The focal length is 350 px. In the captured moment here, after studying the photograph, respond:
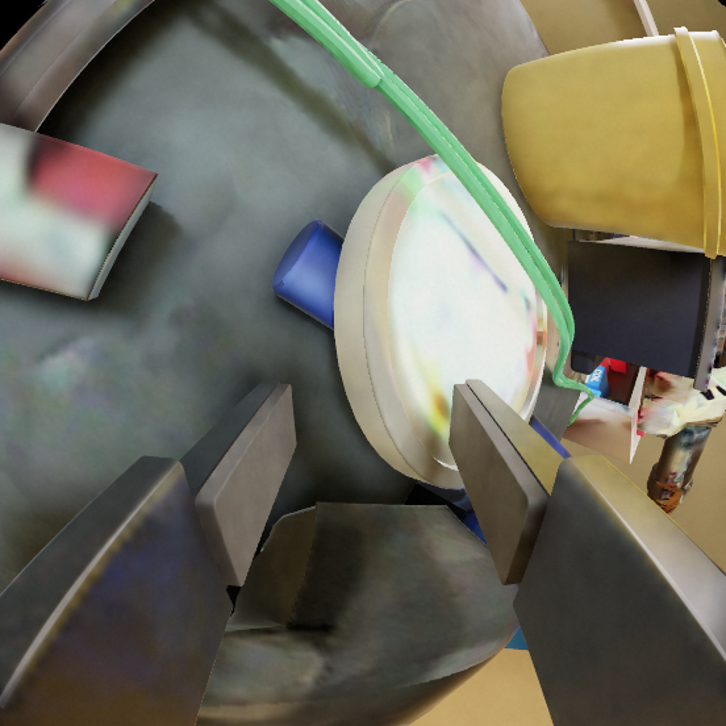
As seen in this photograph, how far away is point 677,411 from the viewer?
0.737 feet

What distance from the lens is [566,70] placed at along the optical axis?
0.091 metres

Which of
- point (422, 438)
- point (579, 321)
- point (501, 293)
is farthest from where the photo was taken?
point (579, 321)

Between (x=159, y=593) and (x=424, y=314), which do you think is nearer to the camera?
(x=159, y=593)

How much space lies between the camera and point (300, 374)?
9.5 centimetres

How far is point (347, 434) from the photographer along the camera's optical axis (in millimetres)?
109

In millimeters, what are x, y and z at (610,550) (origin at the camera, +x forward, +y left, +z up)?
(24, -23, -17)

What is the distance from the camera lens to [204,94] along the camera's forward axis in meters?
0.061

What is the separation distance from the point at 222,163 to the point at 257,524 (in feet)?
0.254

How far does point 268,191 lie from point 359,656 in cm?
11.8

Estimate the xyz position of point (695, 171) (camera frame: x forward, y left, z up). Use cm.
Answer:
(6.8, -11.0, 6.8)

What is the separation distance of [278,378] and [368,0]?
13.0cm

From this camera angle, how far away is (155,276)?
0.221 feet

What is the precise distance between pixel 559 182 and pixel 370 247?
0.106 meters

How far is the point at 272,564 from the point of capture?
0.284 feet

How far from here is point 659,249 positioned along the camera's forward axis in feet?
0.440

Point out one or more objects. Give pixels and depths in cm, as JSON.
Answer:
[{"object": "yellow tub", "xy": [614, 141], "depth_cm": 8.7}, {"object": "green cord", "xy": [307, 17], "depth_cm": 4.7}, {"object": "blue pipe", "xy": [312, 278], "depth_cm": 7.8}, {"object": "white red block", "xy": [66, 205], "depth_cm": 3.8}]

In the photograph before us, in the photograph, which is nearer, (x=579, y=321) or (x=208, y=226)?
(x=208, y=226)
